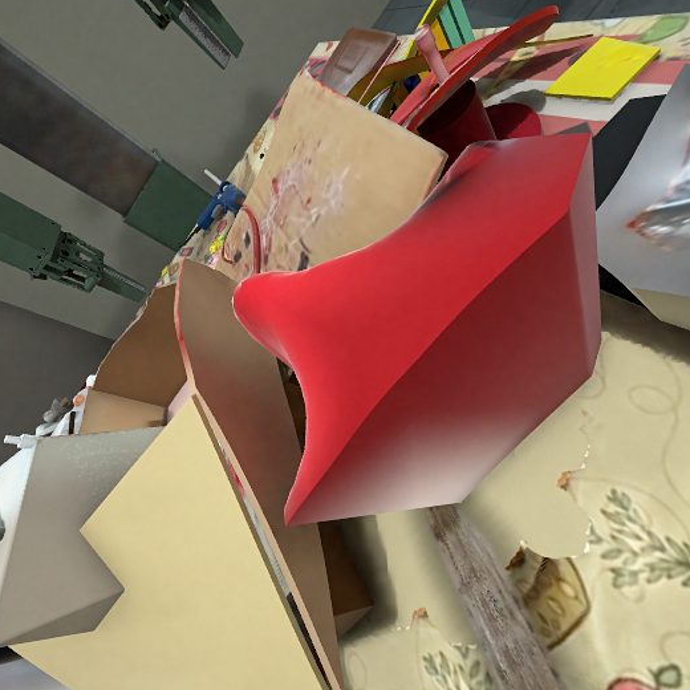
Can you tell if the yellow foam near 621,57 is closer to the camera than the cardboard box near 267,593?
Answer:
nope
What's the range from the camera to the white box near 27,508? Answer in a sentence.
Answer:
Measured from the camera, the white box near 27,508 is 13.5 cm away.
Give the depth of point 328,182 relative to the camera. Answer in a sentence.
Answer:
From the viewpoint of this photo, point 328,182 is 20.1 cm away.
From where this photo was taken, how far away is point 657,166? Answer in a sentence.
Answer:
The camera sees point 657,166 at a depth of 18.0 cm.
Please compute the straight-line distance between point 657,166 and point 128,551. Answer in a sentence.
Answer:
The actual distance between point 657,166 and point 128,551 is close to 29.4 cm.
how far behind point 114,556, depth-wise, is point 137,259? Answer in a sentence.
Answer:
From the viewpoint, point 137,259 is farther than point 114,556 by approximately 213.1 cm.
